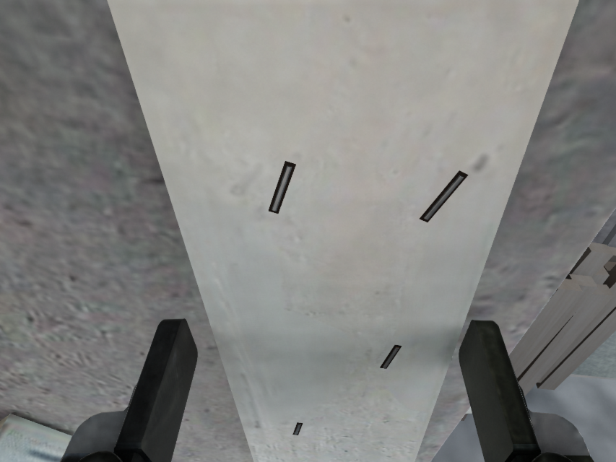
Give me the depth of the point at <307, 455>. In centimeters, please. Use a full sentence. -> The camera is separated from the point at <307, 455> by 18.2 centimeters.
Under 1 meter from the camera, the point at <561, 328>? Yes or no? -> No.
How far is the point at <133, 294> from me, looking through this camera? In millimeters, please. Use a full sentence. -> The distance from the camera to the point at <133, 294> is 174 millimeters.
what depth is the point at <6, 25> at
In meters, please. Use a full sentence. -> Relative to the camera, the point at <6, 25> sits at a depth of 0.106 meters.
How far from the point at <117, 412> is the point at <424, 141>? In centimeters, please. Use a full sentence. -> distance from the point at <424, 141> to the point at <117, 412> is roughly 9.9 centimeters
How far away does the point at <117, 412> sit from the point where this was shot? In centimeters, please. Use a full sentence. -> In this image, the depth of the point at <117, 412> is roughly 10.3 centimeters.
